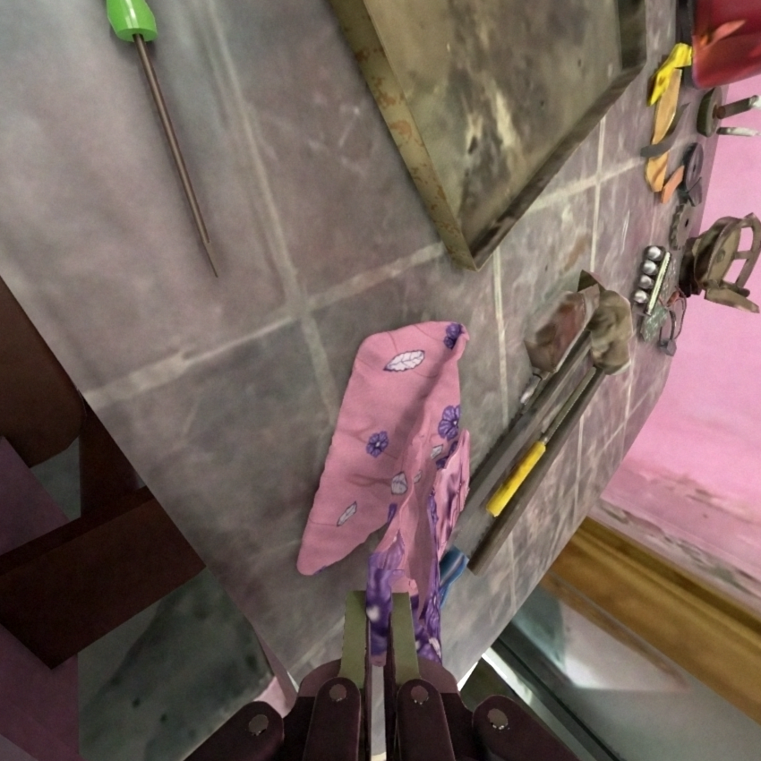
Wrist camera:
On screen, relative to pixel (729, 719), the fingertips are higher.
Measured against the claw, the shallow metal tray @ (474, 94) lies right.
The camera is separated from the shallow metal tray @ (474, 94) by 19.0cm.
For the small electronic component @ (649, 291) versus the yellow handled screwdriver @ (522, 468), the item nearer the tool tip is the yellow handled screwdriver.
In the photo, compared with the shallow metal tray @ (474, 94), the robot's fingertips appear lower.
